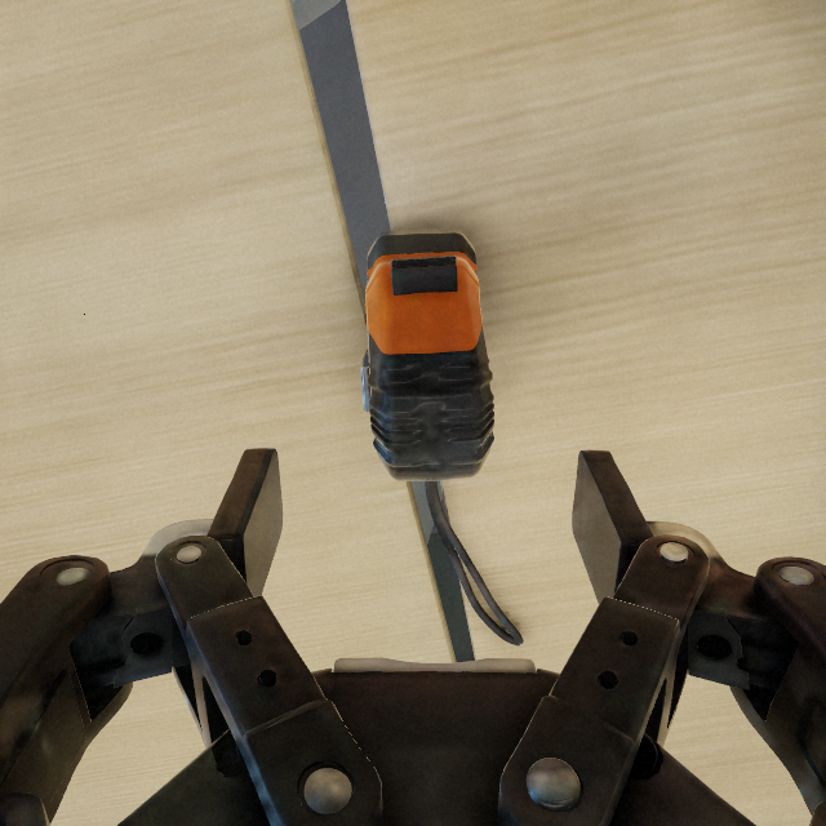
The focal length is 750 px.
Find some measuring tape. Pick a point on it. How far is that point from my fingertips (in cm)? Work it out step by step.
Where the fingertips would meet: at (425, 468), depth: about 18.1 cm
Measuring tape: at (436, 314), depth: about 20.4 cm
Forward = object depth - fingertip depth = 20.4 - 18.1 = 2.3 cm
Right of the fingertips: about 0.3 cm
Down from the fingertips: about -4.0 cm
Distance = sqrt(forward^2 + right^2 + down^2) = sqrt(2.3^2 + 0.3^2 + (-4.0)^2) = 4.6 cm
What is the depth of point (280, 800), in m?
0.080
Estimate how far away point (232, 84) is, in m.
0.232
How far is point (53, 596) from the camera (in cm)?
11.8
